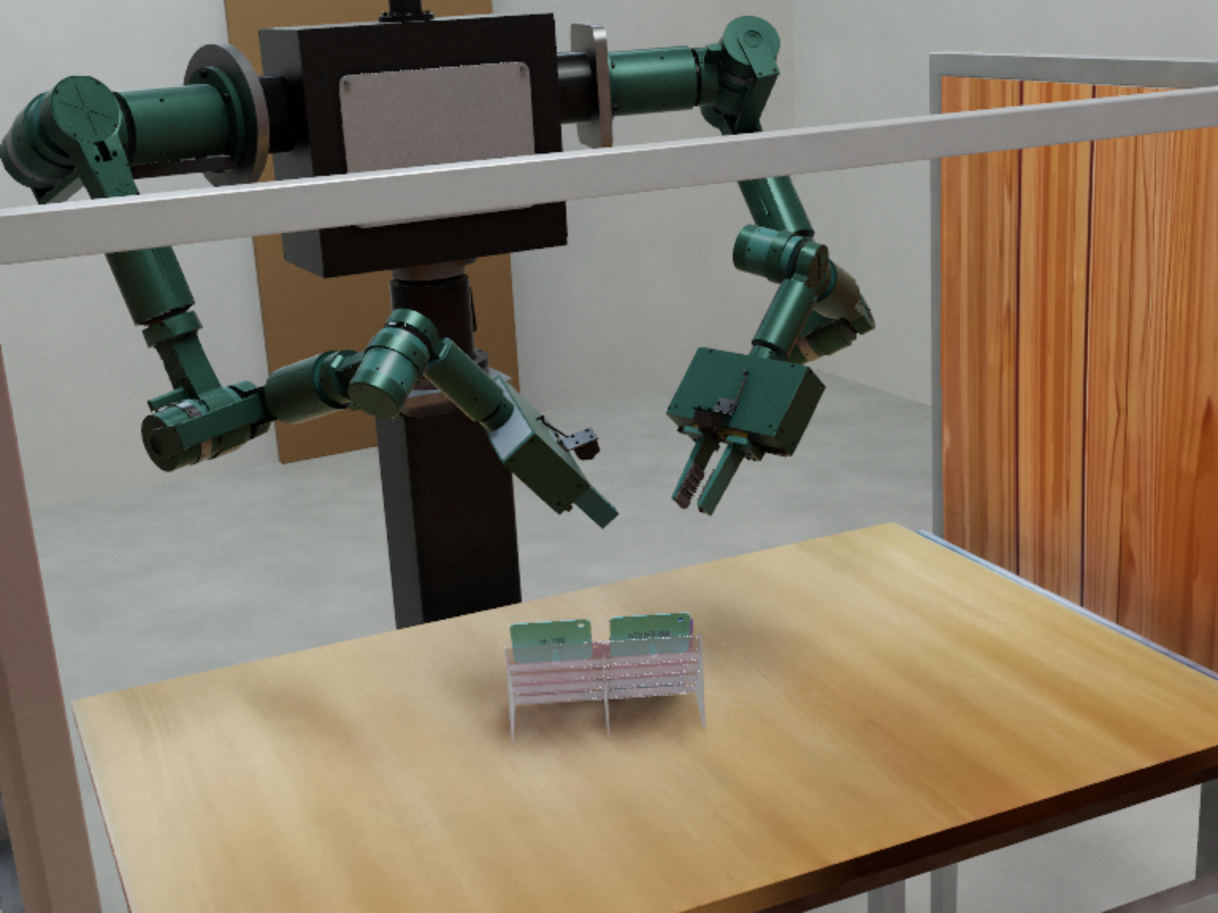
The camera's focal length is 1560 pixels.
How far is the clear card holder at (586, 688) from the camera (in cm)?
164.8
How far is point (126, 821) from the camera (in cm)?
148.4
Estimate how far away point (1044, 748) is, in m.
1.526
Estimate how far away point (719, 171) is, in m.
1.106
